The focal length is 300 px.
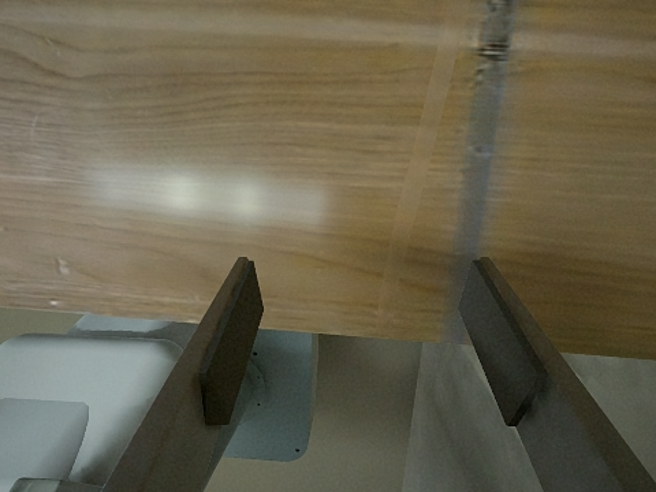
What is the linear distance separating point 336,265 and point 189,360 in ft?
0.513

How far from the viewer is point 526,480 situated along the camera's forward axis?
1.521 ft

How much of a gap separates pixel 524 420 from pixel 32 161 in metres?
0.338

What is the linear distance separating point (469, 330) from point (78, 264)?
29.1 cm

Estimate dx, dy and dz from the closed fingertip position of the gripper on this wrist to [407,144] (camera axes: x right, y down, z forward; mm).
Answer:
(41, -89, 80)

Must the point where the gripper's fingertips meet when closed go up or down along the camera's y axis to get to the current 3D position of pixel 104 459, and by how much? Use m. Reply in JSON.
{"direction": "down", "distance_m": 0.263}

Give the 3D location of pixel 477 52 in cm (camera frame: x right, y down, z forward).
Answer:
(9.9, -12.7, 19.3)

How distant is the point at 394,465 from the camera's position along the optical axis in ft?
4.306

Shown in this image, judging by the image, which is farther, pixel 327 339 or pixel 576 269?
pixel 327 339

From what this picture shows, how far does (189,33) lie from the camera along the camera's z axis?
0.210 m

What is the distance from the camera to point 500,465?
1.776 ft

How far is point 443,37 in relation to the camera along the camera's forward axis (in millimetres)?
193

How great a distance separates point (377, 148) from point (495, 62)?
93 mm

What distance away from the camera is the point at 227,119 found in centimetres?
22.0

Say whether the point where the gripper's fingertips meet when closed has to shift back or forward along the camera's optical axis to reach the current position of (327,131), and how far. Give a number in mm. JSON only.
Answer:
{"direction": "forward", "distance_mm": 84}

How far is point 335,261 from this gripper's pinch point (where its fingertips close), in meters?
0.104

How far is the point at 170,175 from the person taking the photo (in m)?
0.233

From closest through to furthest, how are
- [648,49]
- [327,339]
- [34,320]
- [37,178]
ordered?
[648,49] < [37,178] < [327,339] < [34,320]

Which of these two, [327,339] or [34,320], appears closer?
[327,339]

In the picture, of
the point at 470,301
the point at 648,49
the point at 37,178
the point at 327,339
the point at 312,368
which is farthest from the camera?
the point at 327,339

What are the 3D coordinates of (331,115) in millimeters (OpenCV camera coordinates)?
(3, -91, 211)

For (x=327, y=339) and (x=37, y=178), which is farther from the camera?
(x=327, y=339)

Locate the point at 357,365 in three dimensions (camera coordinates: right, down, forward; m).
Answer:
(0.125, 0.484, 1.225)

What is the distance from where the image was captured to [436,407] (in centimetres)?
92.6

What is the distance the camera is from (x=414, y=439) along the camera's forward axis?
115.6cm

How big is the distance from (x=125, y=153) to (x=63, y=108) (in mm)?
51

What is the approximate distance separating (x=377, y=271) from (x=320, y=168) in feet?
0.288
